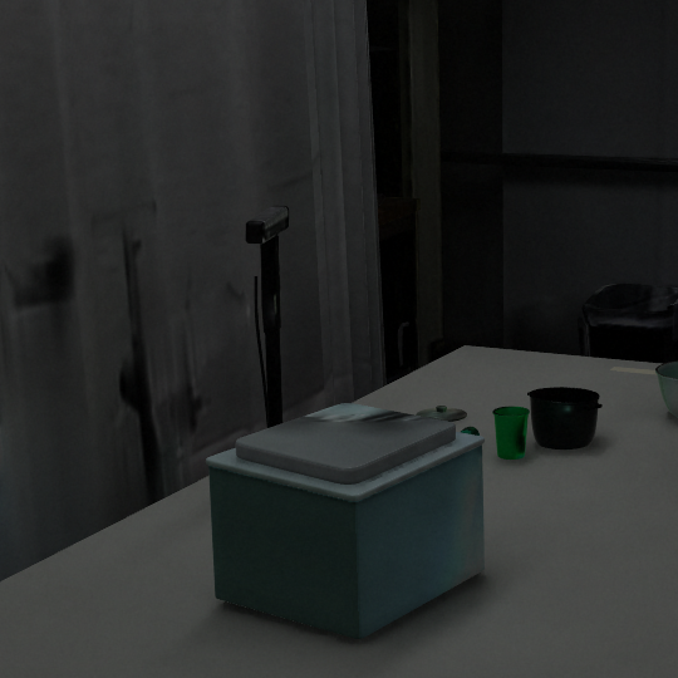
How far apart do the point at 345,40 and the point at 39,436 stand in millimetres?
1348

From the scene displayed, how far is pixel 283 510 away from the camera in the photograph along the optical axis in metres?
2.251

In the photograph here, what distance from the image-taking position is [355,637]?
7.282ft

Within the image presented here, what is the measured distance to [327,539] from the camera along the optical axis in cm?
221.7

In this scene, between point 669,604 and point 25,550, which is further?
point 25,550

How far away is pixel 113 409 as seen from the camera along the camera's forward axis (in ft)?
9.430

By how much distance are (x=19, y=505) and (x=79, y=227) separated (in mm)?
432

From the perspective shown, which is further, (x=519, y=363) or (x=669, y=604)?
(x=519, y=363)

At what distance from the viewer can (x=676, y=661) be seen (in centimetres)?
214.3

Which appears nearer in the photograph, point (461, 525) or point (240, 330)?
point (461, 525)

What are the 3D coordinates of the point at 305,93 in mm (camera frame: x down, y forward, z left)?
(-461, 3396, 63)

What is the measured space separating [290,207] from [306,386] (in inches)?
13.67

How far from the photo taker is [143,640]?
2.248 meters

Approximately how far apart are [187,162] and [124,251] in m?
0.240

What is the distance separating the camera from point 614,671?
2120mm

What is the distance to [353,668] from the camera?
7.044 ft

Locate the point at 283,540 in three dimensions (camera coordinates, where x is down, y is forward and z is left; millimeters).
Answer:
(252, 2261, 70)
